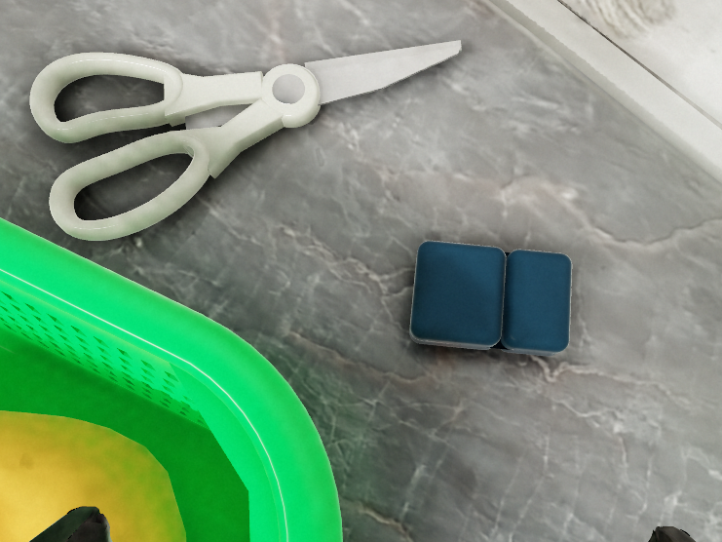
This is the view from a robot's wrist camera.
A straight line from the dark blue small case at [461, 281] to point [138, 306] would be 124 millimetres long.
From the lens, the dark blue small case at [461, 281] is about 232 millimetres away.
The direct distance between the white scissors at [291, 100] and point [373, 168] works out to 46 millimetres.
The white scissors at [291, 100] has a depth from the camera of 267 millimetres.
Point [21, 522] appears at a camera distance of 163 millimetres.
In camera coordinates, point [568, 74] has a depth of 282 millimetres.
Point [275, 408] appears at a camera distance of 146 millimetres.
